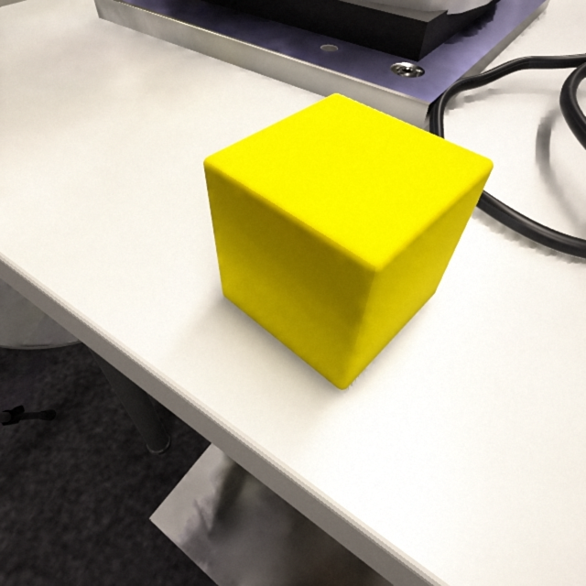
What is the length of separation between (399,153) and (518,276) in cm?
7.5

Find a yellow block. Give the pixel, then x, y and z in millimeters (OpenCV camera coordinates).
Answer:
[365, 237], at (14, -11, 80)

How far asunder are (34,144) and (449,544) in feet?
0.720

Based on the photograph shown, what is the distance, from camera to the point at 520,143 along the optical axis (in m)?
0.203

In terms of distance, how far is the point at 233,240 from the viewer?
107 millimetres

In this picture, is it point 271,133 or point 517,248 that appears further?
point 517,248

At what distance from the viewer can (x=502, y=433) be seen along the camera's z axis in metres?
0.108

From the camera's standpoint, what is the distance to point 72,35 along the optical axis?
10.83 inches

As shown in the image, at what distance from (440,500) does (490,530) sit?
0.038ft

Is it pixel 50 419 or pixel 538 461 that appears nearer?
pixel 538 461

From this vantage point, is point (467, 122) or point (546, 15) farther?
point (546, 15)

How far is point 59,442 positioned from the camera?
32.23 inches

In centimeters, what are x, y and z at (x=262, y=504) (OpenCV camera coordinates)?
(-4.5, 31.0, 60.4)

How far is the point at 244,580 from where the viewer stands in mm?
545

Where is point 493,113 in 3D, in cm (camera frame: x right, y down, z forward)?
(10.8, -9.6, 22.2)

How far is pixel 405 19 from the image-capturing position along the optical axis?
0.219 m

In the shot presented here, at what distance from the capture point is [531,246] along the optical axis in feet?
0.508

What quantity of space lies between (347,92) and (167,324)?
16.3 centimetres
